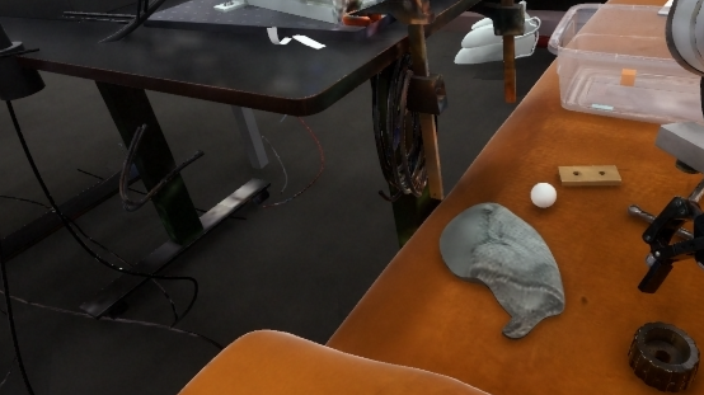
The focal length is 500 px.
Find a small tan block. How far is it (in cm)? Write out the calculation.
Location: (568, 174)
Endpoints: (559, 176), (618, 175)
Size in pixels = √((618 - 559)² + (176 - 175)²) = 59 px
Physical size ≈ 8.8 cm
Depth = focal length × physical size / size in pixels = 500 × 8.8 / 59 = 74.6 cm
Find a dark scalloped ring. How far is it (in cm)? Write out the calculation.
Location: (641, 354)
Endpoints: (651, 387), (676, 327)
Size in pixels = √((676 - 651)² + (387 - 327)²) = 65 px
Physical size ≈ 6.4 cm
Depth = focal length × physical size / size in pixels = 500 × 6.4 / 65 = 49.2 cm
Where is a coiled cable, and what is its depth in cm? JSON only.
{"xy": [390, 106], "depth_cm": 54.0}
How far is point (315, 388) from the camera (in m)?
0.372
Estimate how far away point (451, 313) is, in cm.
58.6
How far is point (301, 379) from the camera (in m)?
0.380
